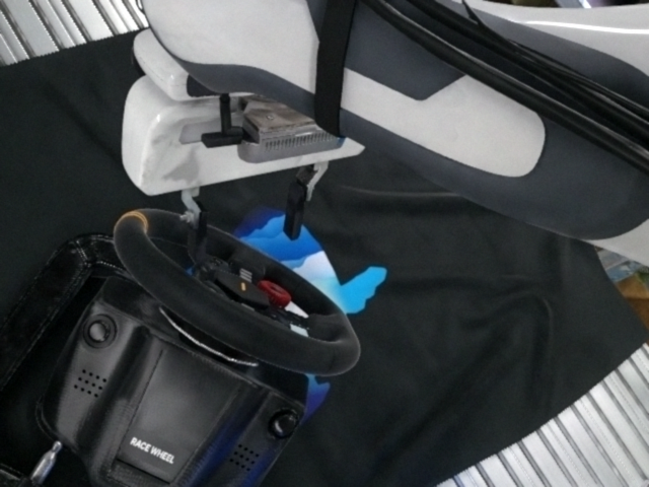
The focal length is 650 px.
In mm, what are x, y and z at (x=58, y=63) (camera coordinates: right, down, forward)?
(-352, -238, 858)

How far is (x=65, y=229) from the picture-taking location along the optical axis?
777mm

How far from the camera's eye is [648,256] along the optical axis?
8.67 inches

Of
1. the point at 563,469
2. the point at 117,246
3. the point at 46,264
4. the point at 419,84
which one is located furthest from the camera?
the point at 563,469

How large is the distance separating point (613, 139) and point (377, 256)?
0.766 metres

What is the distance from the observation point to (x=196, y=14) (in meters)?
0.278

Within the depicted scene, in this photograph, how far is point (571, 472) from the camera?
0.935 metres

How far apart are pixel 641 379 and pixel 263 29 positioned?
100.7 centimetres

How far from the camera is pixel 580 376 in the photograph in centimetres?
100.5

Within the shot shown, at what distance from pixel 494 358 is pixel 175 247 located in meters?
0.474

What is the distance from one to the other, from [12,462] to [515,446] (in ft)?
2.106

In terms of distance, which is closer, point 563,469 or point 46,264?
point 46,264

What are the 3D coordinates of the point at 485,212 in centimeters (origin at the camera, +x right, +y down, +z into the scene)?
(26.0, -5.0, 105.1)

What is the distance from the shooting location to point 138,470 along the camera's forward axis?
0.629 m

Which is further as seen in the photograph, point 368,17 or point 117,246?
point 117,246

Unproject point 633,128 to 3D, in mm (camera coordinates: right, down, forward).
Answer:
(83, -31, 174)

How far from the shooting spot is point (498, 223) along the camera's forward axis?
105.6cm

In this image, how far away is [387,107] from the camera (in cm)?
23.6

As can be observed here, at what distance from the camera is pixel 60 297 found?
2.335 feet

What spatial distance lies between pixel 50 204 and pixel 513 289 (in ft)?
2.211

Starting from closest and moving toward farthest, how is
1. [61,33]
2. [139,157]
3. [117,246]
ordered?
[139,157], [117,246], [61,33]

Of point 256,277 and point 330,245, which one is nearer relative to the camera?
point 256,277

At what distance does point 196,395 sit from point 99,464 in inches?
4.67
